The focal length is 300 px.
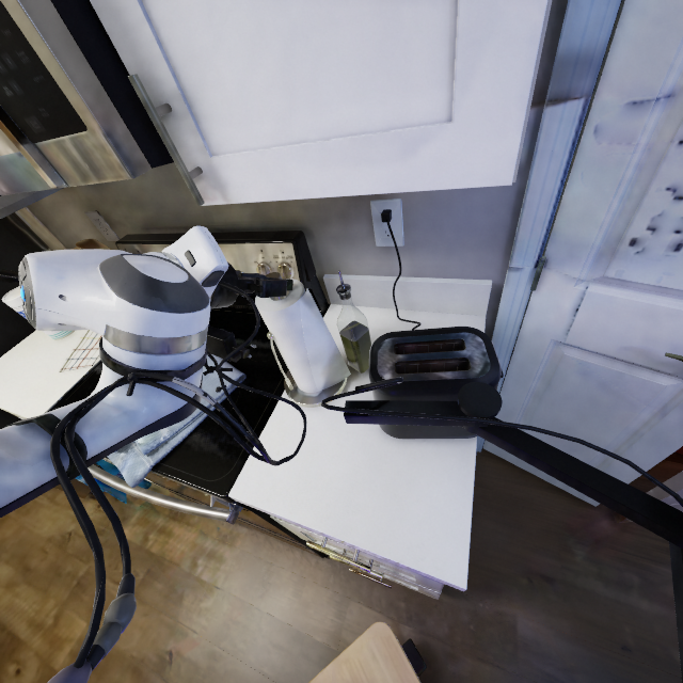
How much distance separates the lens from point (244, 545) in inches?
55.47

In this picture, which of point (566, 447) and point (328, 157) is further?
point (566, 447)

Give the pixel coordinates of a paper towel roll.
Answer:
(295, 392)

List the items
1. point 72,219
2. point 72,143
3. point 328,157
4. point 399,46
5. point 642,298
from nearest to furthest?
point 399,46, point 328,157, point 72,143, point 642,298, point 72,219

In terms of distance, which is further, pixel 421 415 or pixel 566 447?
pixel 566 447

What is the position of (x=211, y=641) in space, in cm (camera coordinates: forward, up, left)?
(120.1, -119.7, 51.7)

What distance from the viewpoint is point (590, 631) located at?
1.020 m

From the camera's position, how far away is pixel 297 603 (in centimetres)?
122.7

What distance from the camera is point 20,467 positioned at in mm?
202

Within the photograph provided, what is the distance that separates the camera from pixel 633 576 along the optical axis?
108.6 centimetres

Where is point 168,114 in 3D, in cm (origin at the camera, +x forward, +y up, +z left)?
(40.3, 30.3, 23.2)

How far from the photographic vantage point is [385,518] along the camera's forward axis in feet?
1.852

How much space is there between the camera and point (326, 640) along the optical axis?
1136 millimetres

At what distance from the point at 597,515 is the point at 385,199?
58.57 inches

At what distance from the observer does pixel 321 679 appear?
0.512 meters

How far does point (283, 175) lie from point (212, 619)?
1674 mm

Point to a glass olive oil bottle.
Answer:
(353,336)

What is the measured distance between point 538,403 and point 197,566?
5.287ft

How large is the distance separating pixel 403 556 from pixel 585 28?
0.861 metres
